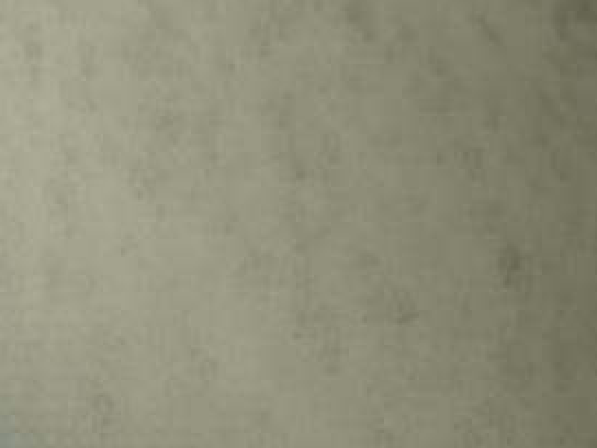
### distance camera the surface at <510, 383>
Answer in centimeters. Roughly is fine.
Approx. 44 cm

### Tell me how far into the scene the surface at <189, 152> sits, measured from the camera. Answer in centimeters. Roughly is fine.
Approx. 49 cm

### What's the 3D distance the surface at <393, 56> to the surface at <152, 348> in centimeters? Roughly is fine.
Approx. 8 cm

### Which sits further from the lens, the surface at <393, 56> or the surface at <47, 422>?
The surface at <393, 56>

